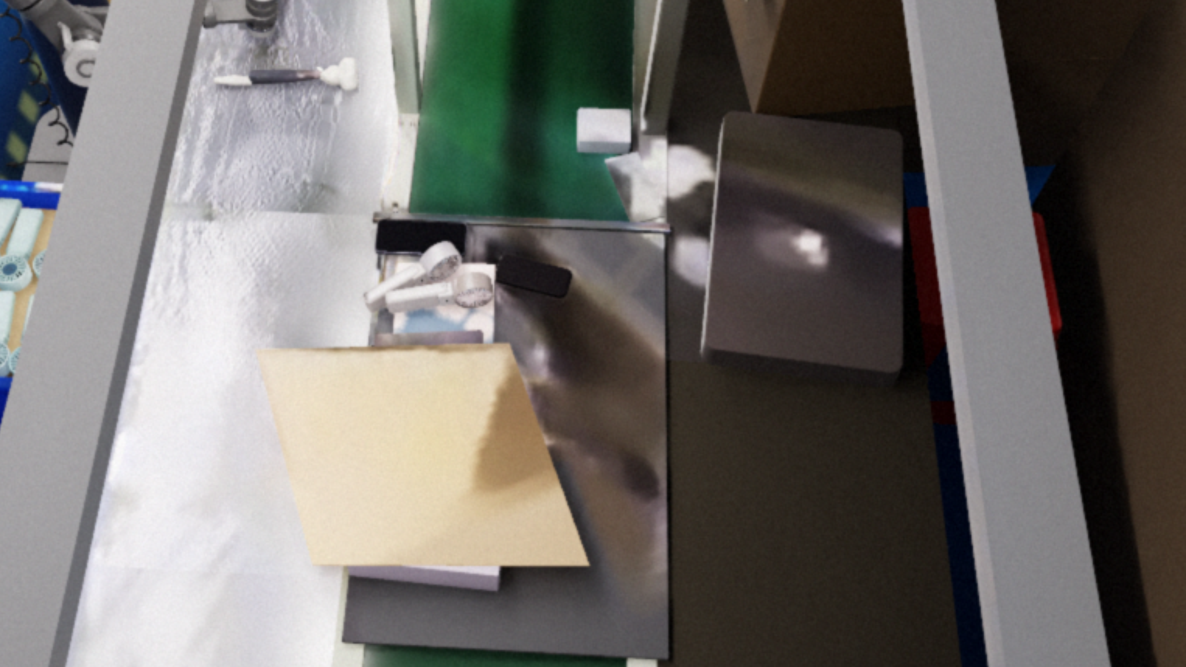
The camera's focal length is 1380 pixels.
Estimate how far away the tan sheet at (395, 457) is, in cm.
209.6
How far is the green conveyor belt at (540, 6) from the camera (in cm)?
267.8
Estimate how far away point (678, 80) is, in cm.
258.3
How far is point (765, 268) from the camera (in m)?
2.31
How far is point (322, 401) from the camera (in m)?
2.15
